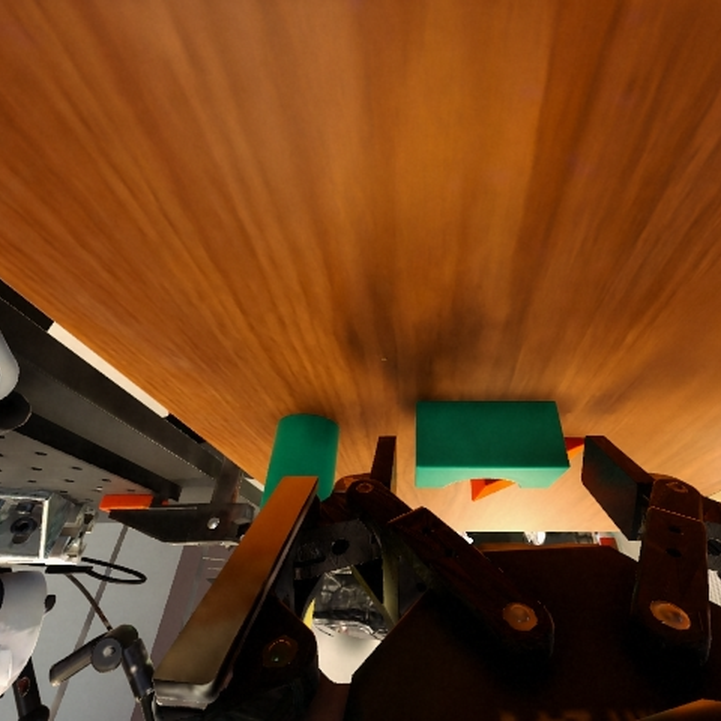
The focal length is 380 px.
Is the surface at column 20, row 446 at a distance of less than 20 cm from the tips of the gripper fingers?
[a] No [b] Yes
[a] No
distance from fingertips to the surface at column 582, row 425?
[a] 8.0 cm [b] 5.4 cm [c] 3.6 cm [d] 2.4 cm
[b] 5.4 cm
